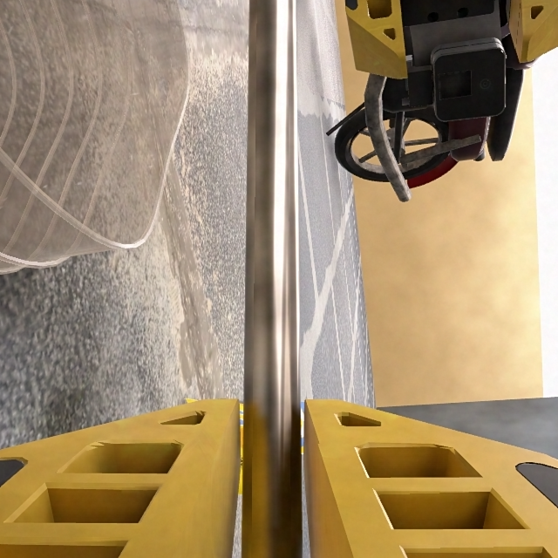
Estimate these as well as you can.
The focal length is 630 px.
Where along the depth axis is the long metal rod near x=280, y=365, counting from the camera? Use centimeters. Roughly 9.4 cm.
For the spot at x=264, y=316 and the spot at x=385, y=449, how much farther from the camera is the first? Use centimeters. Roughly 2.3 cm.
Could you estimate how far the spot at x=454, y=106 is from the camera? Use centimeters. Roughly 38.4 cm.
If you stretched a string from the spot at x=320, y=534 straight to the long metal rod near x=280, y=365, how long would it be? Use centimeters. Roughly 2.7 cm.
